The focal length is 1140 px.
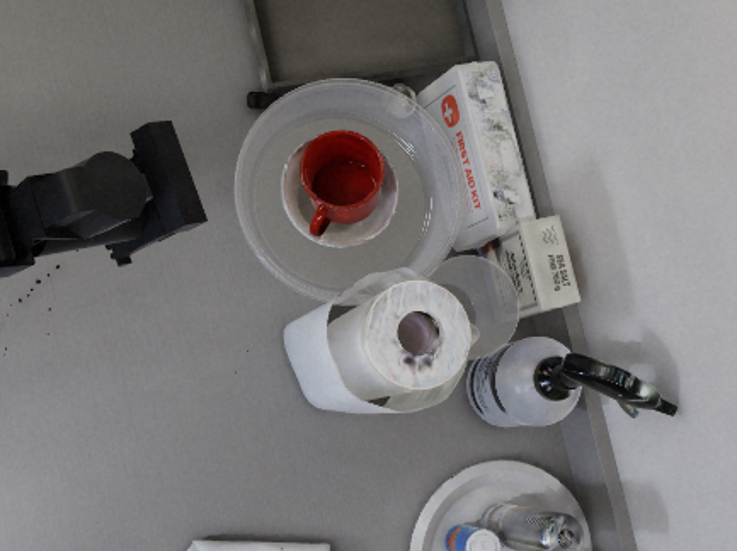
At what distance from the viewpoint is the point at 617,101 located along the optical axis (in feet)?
3.670

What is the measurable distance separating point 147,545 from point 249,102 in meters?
0.511

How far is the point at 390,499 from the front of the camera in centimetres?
134.3

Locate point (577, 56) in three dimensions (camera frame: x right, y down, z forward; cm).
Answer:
(22.0, -23.0, 118.3)

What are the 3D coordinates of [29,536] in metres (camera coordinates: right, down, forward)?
(-0.354, 0.277, 1.260)

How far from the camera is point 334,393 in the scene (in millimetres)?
1141

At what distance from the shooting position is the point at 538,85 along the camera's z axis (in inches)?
51.03

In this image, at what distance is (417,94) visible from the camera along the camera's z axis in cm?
141.8

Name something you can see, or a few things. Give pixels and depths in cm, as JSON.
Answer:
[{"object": "spray bottle", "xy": [543, 364], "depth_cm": 121.3}, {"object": "sea salt box", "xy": [526, 247], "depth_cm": 123.8}, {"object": "white paper towel roll", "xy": [380, 354], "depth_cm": 107.6}]

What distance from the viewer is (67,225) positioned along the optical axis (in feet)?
3.074

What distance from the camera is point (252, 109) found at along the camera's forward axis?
1373mm

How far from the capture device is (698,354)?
1.062m
